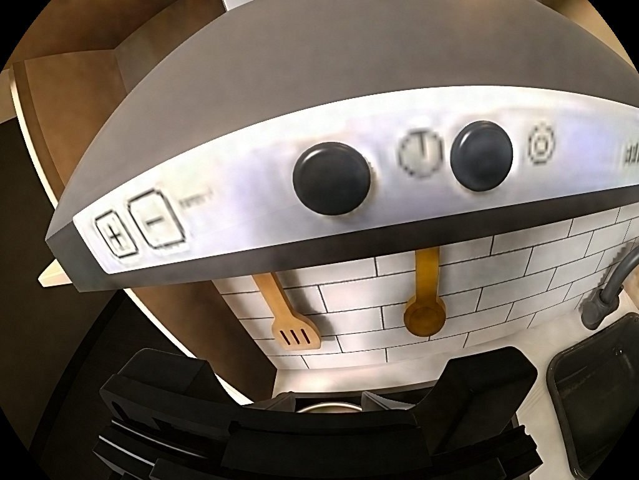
**The yellow spoon at 419,318 or the wooden slotted spatula at 307,338: which one is farther away from the camera? Use a full sentence.**
Comparing the wooden slotted spatula at 307,338 and the yellow spoon at 419,318, the more distant object is the wooden slotted spatula.

**Give me the direct distance from the faucet at 586,316 to the yellow spoon at 419,318. Use a full sentence.**
Taking depth into account, the faucet at 586,316 and the yellow spoon at 419,318 are 11 inches apart.

**Length of the straight line joining the wooden slotted spatula at 307,338 and the point at 464,172? Use a full sentence.**
Going straight from the wooden slotted spatula at 307,338 to the point at 464,172 covers 8 inches.

**Given the point at 541,270 and the point at 450,52, return the one closer to the camera. Use a full sentence.**
Between the point at 541,270 and the point at 450,52, the lens is nearest to the point at 450,52.

